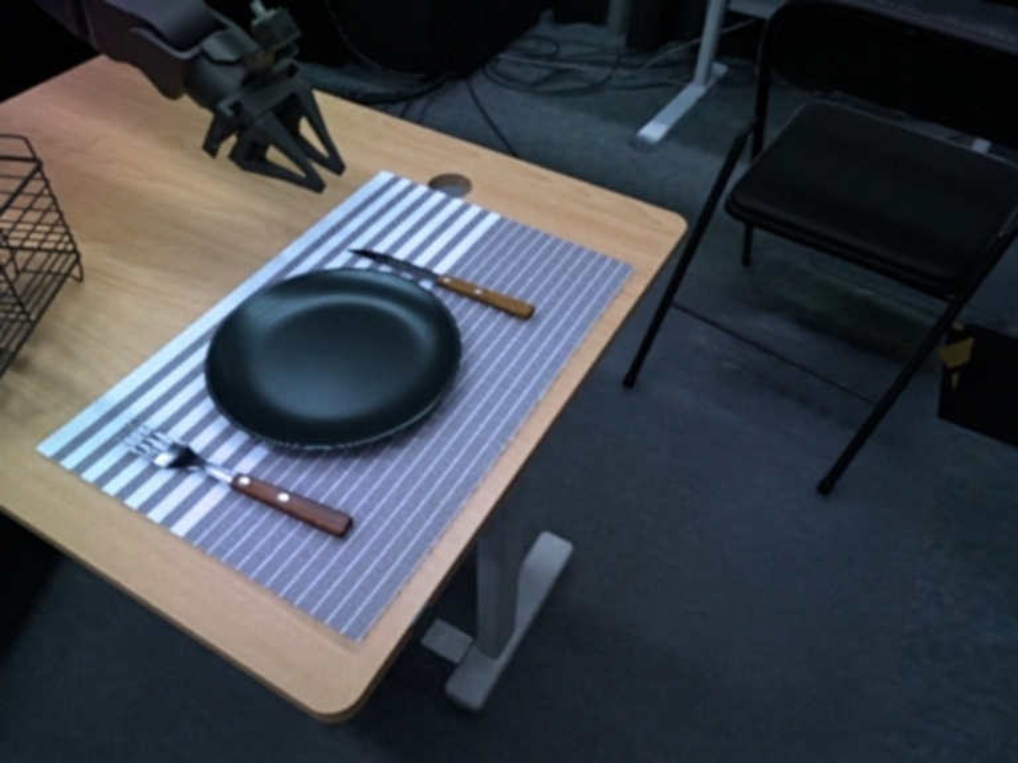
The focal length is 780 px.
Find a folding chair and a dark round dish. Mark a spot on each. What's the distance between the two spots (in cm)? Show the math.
Folding chair: at (941, 247), depth ≈ 120.4 cm
Dark round dish: at (341, 391), depth ≈ 64.0 cm
Difference across the image ≈ 83.2 cm
Depth difference = 120.4 - 64.0 = 56.4 cm
Distance = √(difference across the image² + depth difference²) = √(83.2² + 56.4²) = 100.5 cm
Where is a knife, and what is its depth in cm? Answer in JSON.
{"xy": [492, 297], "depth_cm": 71.8}
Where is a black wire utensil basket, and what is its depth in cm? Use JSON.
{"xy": [77, 258], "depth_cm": 71.1}
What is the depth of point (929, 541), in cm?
131.9
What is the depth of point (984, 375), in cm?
157.2
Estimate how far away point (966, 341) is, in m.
1.636
